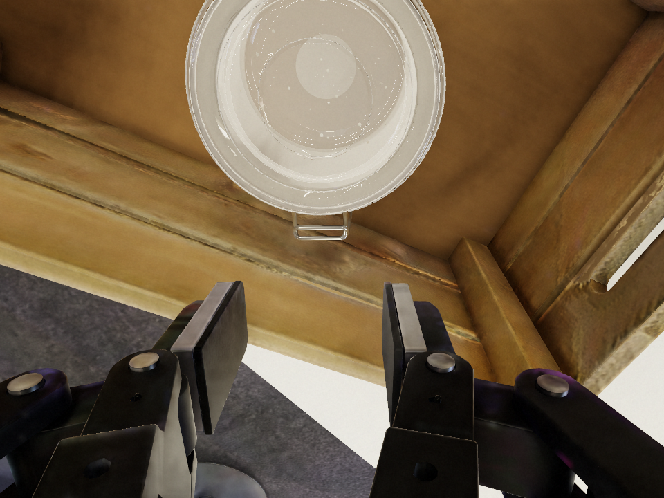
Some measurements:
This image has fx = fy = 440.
In this image, which is closer: the clear glass jar located at x=274, y=77 or the spot at pixel x=651, y=380? Return JSON.
=> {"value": "clear glass jar located at x=274, y=77"}
Please report the distance between the lens and the spot at pixel x=615, y=403. (in cm) Return JSON.
=> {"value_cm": 38.0}
Work out how far the clear glass jar located at x=274, y=77 is from the spot at pixel x=166, y=220. (in cm) Return JSON.
=> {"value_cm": 9.3}
Compute the depth difference, the spot at pixel x=245, y=422 minus the spot at pixel x=166, y=220. (in cm) Return JSON.
=> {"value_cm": 125.8}
70 cm: is the spot at pixel x=155, y=315 farther than that from the camera? Return JSON.
=> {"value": true}
How much distance separates the camera from the spot at pixel x=453, y=103 in cm? Return JSON.
=> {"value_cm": 25.6}
From the camera's point of view, is the spot at pixel x=447, y=23 more than 10 cm away? Return JSON.
=> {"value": true}
